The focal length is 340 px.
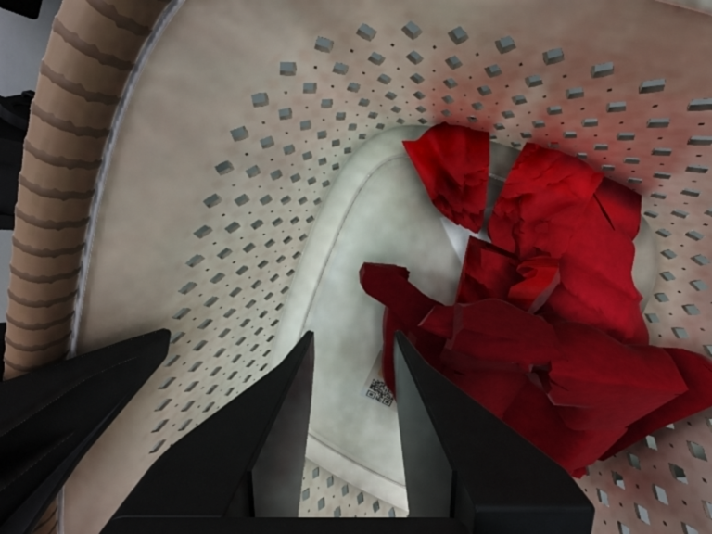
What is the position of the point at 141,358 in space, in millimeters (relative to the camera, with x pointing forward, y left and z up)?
(111, 71, -30)

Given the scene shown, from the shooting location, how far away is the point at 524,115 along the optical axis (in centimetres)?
13.3

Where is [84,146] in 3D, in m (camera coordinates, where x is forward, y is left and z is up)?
(0.073, 0.059, 0.026)

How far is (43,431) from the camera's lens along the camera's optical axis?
93 millimetres

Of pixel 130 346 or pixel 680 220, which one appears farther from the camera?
pixel 680 220

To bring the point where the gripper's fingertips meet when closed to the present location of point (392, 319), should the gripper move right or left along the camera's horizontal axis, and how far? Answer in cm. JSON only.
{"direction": "right", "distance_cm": 2.2}

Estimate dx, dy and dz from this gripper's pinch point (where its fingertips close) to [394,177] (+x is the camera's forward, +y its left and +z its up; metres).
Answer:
(0.064, -0.023, 0.083)

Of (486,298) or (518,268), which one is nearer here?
(518,268)

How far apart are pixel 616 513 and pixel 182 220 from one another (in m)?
0.229

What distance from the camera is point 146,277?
0.114 m

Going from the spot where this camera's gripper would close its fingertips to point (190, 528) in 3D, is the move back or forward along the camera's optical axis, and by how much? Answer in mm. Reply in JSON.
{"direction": "back", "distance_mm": 81}

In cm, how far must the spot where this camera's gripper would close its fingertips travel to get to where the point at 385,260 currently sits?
8.4

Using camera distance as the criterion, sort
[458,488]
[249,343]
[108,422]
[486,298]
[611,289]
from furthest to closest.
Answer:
[249,343] → [486,298] → [611,289] → [108,422] → [458,488]

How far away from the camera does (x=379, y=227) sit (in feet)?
0.671

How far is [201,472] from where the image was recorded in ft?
0.206

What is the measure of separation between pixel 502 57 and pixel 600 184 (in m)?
0.093

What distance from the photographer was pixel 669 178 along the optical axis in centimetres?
13.0

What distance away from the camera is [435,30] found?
0.306ft

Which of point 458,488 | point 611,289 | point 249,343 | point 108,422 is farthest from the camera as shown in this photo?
point 249,343

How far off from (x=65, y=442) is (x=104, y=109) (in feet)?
0.317

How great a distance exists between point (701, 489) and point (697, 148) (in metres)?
0.128

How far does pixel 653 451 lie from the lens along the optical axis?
0.501 ft

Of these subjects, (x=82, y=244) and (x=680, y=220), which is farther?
(x=680, y=220)

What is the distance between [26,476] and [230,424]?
0.232ft

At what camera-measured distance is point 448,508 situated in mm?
66

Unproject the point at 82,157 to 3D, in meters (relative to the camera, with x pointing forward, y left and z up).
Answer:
(0.074, 0.060, 0.024)
